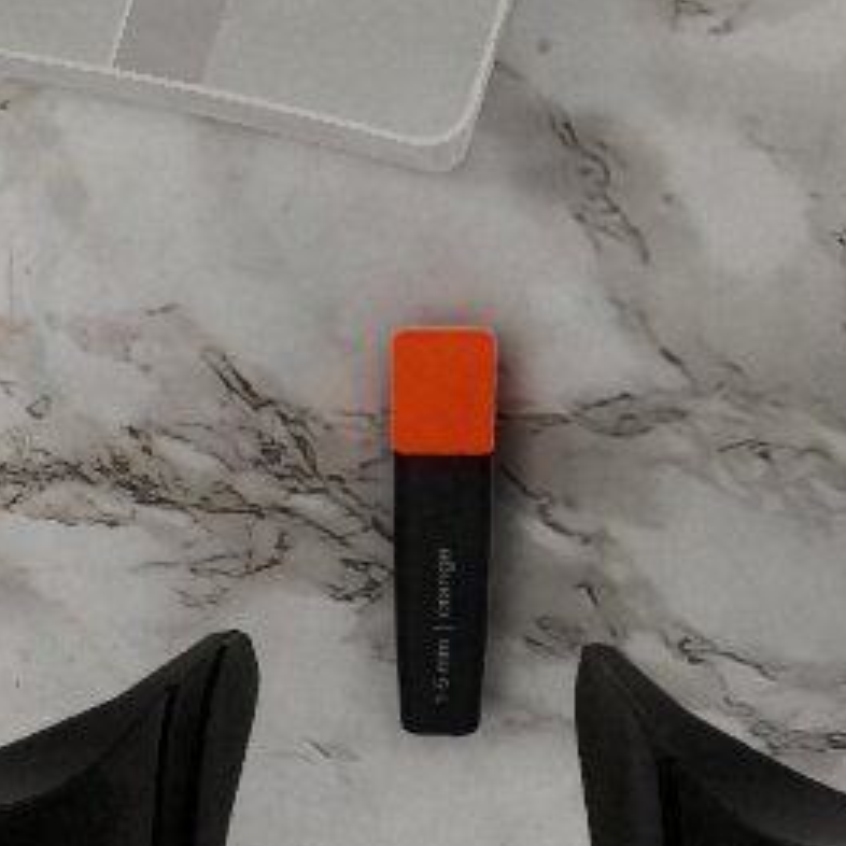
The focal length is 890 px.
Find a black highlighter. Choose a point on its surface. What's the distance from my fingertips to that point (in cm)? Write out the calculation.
Where the fingertips would meet: pixel (418, 625), depth ≈ 14.0 cm
Black highlighter: pixel (443, 682), depth ≈ 21.7 cm
Ahead = object depth - fingertip depth = 21.7 - 14.0 = 7.7 cm
Right of the fingertips ≈ 0.4 cm
Down from the fingertips ≈ 3.0 cm
Total distance = √(ahead² + right² + down²) = √(7.7² + 0.4² + 3.0²) = 8.3 cm
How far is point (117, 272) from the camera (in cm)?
21.2
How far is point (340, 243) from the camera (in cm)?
21.0
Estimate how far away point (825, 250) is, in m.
0.207
